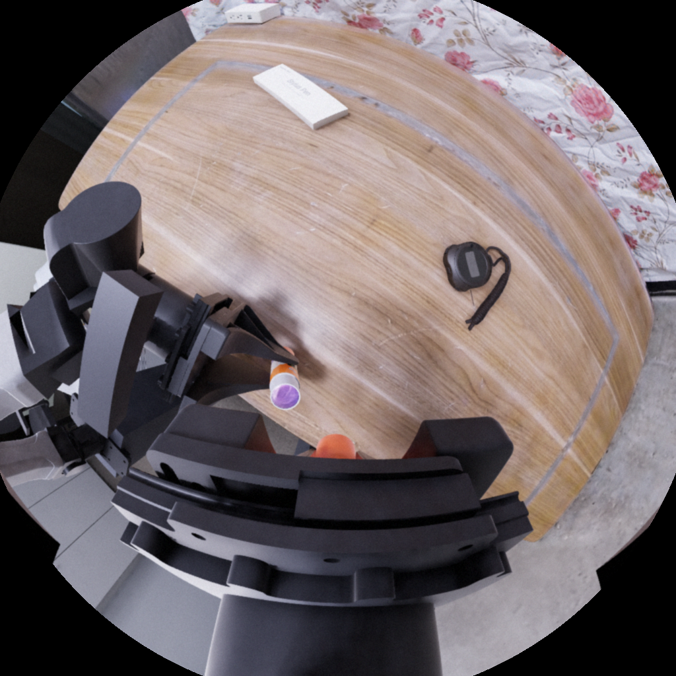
In this picture, how far from the camera is the white flat long box near <317, 101>?
a. 54.9 centimeters
b. 25.2 centimeters
Answer: b
1 centimeter — is the spot at <150, 502> closer than that to the camera?
a. Yes
b. No
Answer: b
dist the white flat long box near <317, 101> to the spot at <395, 327>?
a. 35.0 centimeters
b. 19.2 centimeters
Answer: a
How far apart, point to point, are the spot at <554, 237> and the spot at <186, 259>?
a. 26.5 centimeters
b. 56.9 centimeters
c. 5.8 centimeters
d. 12.4 centimeters
Answer: b
Please report the distance between the lens and the spot at <186, 259>.
a. 28.6 centimeters
b. 14.2 centimeters
Answer: a
Checking: how far is the spot at <87, 406> from my camera right now?
a. 4.6 centimeters
b. 8.5 centimeters
Answer: b
Quick check: how far is the spot at <476, 162> from the spot at <520, 164>?
a. 20.5 centimeters
b. 10.5 centimeters
Answer: b
